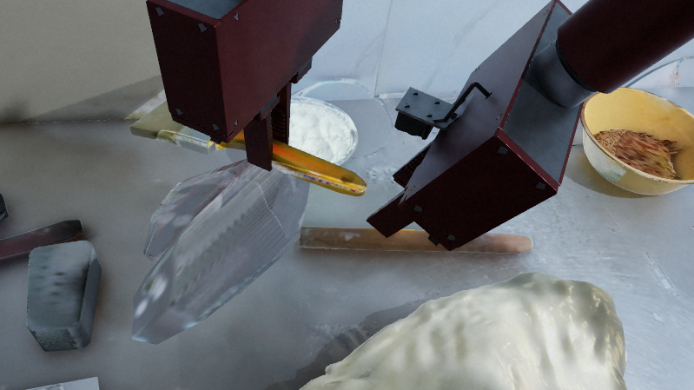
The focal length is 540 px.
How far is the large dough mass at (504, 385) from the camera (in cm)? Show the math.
Actual span ≈ 31.9 cm
Edge pixels: (301, 387), (626, 385)
Apparent span = √((626 - 301)² + (387 - 385)²) = 325 px
Distance = focal length × actual span / apparent span = 540 × 31.9 / 325 = 53.0 cm
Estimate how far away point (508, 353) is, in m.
0.496
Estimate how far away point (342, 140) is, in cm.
77.2
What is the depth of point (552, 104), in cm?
29.6
